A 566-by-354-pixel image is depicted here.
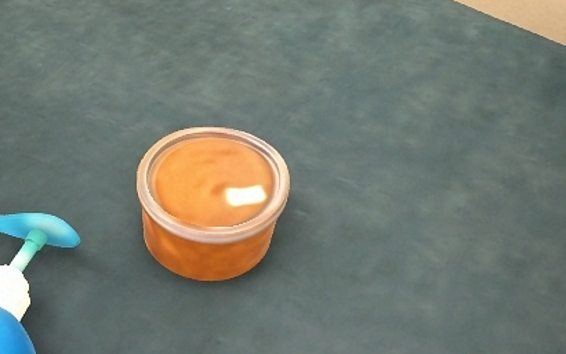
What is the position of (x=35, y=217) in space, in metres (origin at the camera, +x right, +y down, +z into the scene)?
(-0.147, 0.024, 0.472)

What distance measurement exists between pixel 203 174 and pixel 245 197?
0.031m

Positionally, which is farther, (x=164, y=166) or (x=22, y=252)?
(x=164, y=166)

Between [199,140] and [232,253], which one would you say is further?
[199,140]

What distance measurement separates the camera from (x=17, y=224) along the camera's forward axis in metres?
0.475

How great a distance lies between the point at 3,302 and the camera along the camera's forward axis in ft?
1.414

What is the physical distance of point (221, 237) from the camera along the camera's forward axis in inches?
18.24

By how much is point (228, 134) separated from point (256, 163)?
0.029m

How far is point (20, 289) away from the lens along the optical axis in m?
0.440

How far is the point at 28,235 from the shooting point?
1.549 feet

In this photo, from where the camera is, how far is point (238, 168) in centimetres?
50.3

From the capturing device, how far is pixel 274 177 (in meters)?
0.499

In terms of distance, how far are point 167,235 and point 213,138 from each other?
7.6 centimetres

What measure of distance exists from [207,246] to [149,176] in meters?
0.059

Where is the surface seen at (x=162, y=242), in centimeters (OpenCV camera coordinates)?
(-7.5, 4.0, 49.1)

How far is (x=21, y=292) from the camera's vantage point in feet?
1.446
